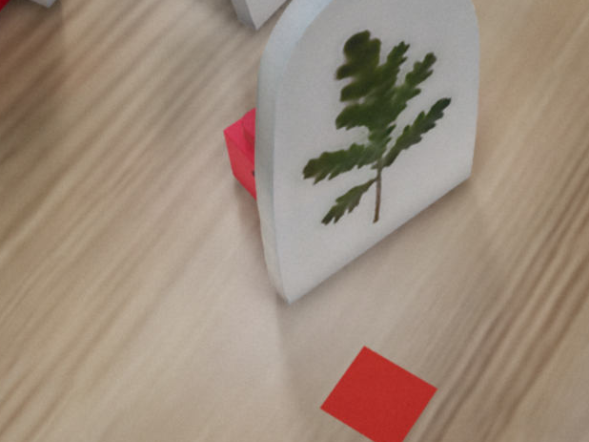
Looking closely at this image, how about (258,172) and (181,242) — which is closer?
(258,172)

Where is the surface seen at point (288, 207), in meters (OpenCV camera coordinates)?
(-0.001, -0.003, 0.260)

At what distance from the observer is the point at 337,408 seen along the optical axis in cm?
28.0

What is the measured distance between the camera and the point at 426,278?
0.29 m

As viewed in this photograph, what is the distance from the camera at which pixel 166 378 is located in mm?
287

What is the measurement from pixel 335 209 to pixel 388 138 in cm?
2.0

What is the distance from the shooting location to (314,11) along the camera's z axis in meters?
0.22

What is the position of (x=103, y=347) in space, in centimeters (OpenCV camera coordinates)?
(-4.4, 2.9, 29.2)

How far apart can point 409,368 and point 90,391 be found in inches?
2.85

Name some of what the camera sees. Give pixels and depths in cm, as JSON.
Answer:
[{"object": "white card", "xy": [341, 52], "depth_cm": 23.2}]

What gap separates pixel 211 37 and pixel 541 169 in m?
0.10

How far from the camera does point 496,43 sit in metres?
0.33

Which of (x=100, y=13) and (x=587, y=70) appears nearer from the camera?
(x=587, y=70)

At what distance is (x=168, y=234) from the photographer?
12.06 inches

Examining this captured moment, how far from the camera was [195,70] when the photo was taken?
331mm

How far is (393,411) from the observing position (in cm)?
27.8

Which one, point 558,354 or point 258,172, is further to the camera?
point 558,354

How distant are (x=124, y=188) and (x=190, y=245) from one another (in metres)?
0.02
